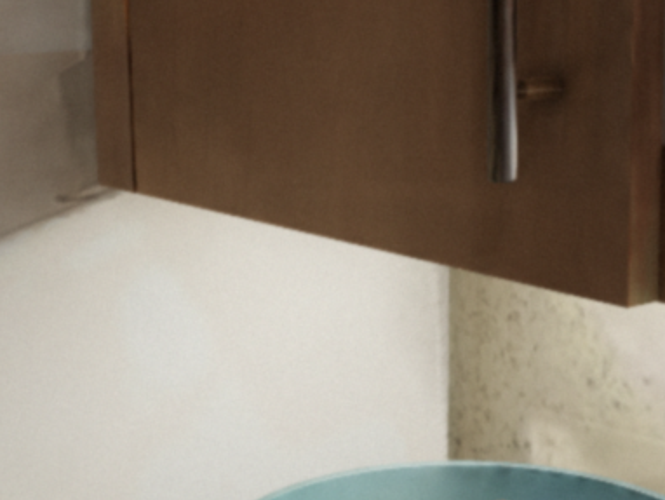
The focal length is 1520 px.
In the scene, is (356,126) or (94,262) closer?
(356,126)

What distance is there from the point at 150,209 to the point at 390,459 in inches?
11.76

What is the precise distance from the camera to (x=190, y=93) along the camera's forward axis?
86.9cm

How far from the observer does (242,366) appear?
3.490ft

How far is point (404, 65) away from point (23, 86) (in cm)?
31.0

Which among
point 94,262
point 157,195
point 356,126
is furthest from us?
point 94,262

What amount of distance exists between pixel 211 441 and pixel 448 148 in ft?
1.40

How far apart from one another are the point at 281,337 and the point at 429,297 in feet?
0.46

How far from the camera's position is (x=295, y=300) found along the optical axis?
108.3 centimetres

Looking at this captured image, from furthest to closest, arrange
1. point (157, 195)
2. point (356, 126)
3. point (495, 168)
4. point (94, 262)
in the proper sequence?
point (94, 262) > point (157, 195) > point (356, 126) > point (495, 168)

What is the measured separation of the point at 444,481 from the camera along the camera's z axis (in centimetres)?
97.4

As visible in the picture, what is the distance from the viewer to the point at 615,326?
1037mm

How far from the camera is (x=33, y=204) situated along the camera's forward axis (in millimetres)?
946

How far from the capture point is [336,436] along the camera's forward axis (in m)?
1.13

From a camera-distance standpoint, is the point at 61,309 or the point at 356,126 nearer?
the point at 356,126

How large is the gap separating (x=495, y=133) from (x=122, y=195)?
419mm

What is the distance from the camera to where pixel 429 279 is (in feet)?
3.80

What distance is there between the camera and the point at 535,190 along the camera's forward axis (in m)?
0.65

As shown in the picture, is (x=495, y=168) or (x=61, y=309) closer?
(x=495, y=168)

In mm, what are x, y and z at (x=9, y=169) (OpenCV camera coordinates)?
(-197, -49, 932)

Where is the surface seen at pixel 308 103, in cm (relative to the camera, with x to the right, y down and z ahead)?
(-1.2, -7.5, 77.8)

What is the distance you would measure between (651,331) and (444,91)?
1.245 feet

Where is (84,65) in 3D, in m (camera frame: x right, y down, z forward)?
(-0.155, -0.115, 0.952)
